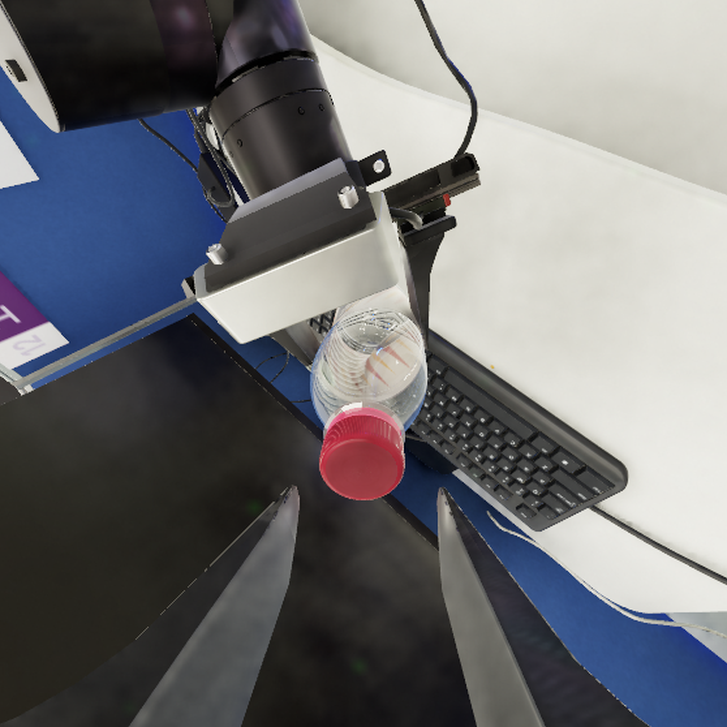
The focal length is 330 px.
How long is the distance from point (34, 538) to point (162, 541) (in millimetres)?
113

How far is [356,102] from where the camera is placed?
0.935 ft

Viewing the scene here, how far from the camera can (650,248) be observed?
0.20 meters

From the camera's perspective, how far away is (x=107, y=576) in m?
0.30

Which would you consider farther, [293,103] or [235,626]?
[293,103]

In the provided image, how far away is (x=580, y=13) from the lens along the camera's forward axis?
0.21 meters

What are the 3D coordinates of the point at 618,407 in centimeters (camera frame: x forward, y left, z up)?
(26.6, -21.4, -3.7)

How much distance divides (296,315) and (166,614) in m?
0.09

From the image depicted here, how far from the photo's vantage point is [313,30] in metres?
0.33

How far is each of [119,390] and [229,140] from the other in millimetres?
385

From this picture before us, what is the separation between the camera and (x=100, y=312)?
2.016 ft

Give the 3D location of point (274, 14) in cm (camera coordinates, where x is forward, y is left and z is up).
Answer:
(13.5, 3.4, 13.5)

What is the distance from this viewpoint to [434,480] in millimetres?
534

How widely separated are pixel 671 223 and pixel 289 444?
1.254 ft

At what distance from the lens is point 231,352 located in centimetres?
47.4

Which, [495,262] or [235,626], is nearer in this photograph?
[235,626]

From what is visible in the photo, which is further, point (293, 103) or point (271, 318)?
point (293, 103)
